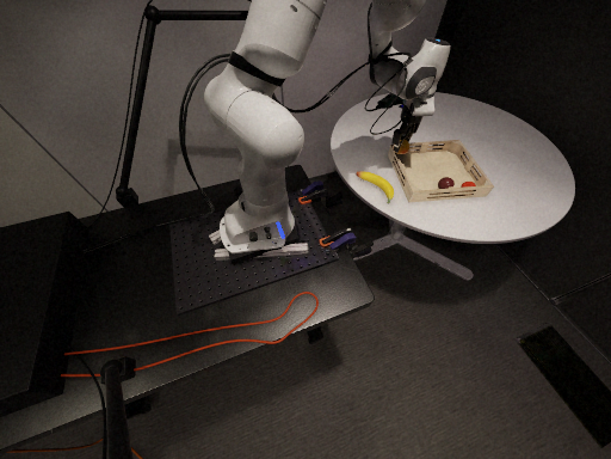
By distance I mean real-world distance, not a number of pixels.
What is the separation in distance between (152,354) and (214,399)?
0.798 meters

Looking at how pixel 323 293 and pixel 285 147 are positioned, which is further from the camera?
pixel 323 293

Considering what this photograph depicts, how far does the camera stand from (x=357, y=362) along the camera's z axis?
1.298 m

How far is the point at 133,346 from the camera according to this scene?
1.991ft

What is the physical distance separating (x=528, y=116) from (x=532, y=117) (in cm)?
2.5

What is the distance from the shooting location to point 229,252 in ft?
2.328

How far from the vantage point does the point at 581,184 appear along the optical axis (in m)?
1.183

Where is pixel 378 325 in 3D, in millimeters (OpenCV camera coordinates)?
(406, 532, 1404)

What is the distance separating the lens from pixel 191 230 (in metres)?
0.802

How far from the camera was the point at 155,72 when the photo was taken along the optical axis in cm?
116.5

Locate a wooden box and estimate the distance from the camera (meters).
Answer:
(436,164), 1.060 meters

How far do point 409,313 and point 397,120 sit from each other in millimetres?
1045

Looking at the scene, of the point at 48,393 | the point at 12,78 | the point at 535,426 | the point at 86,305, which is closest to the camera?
the point at 48,393

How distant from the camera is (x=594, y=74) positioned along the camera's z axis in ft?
3.415

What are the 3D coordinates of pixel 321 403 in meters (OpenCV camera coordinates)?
(0.076, 0.821, 1.199)

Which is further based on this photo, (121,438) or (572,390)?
(572,390)

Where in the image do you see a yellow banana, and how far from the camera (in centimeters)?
(388, 190), 93.8 centimeters

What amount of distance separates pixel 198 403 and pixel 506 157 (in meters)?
1.781

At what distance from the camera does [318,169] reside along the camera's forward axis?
2.025 meters
